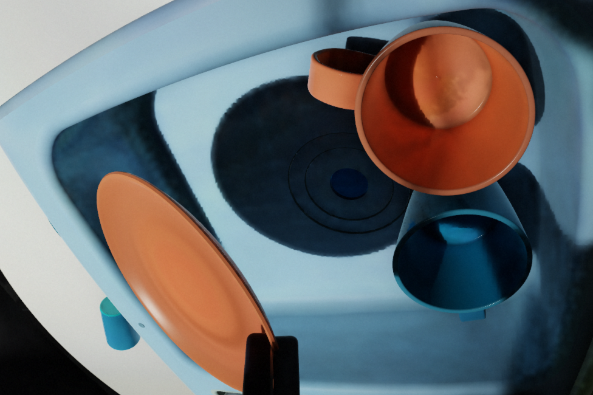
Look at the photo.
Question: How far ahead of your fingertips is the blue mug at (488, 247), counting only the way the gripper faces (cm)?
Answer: 6.0 cm

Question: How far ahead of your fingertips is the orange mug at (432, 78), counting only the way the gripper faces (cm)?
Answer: 7.9 cm

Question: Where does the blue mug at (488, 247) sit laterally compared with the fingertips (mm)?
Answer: right 101 mm

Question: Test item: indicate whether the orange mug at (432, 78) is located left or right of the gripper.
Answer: right

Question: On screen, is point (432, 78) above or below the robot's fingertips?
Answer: above

